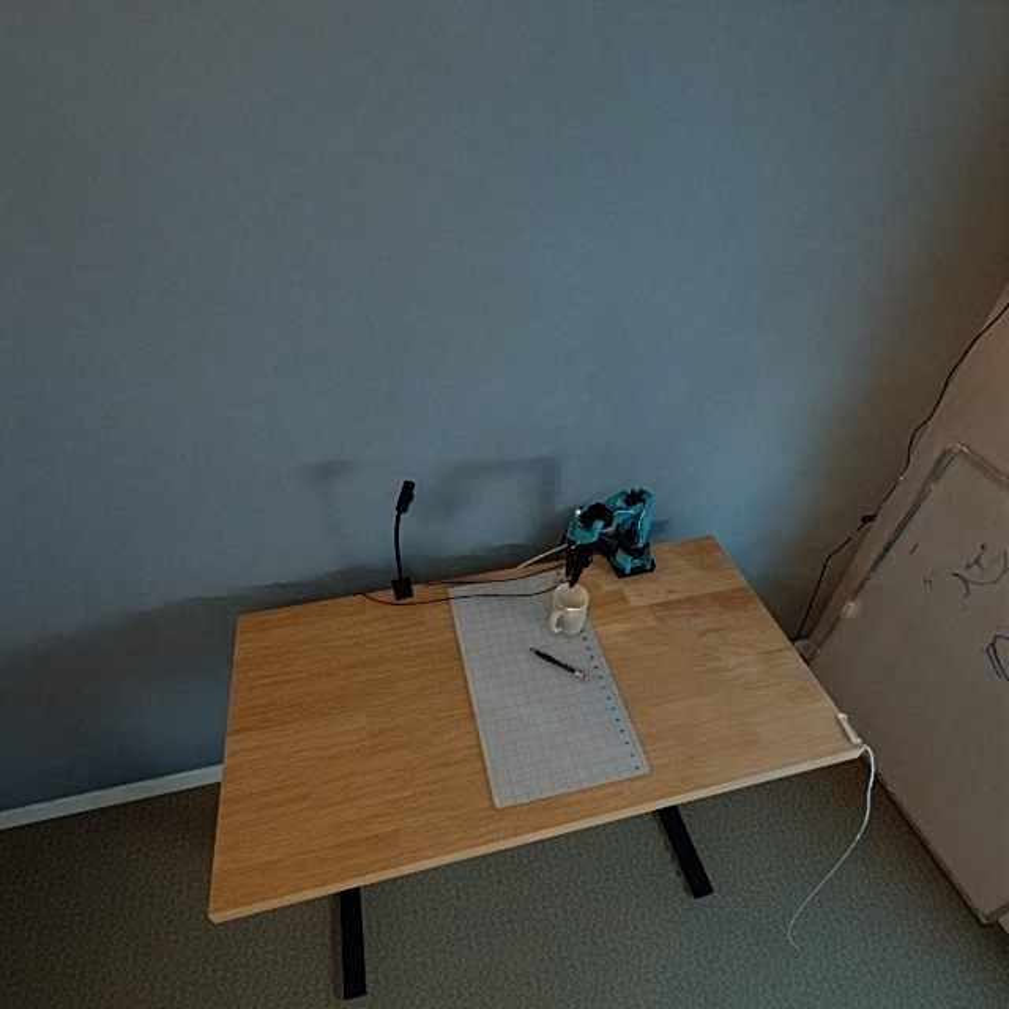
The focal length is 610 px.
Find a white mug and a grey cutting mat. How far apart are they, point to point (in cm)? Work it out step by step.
White mug: pixel (568, 598), depth ≈ 141.7 cm
Grey cutting mat: pixel (551, 714), depth ≈ 125.0 cm
Difference across the image ≈ 21.8 cm
Depth difference = 141.7 - 125.0 = 16.7 cm
Straight-line distance = √(difference across the image² + depth difference²) = √(21.8² + 16.7²) = 27.5 cm
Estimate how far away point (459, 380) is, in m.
1.303
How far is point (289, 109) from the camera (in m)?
0.933
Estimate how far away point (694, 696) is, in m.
1.291
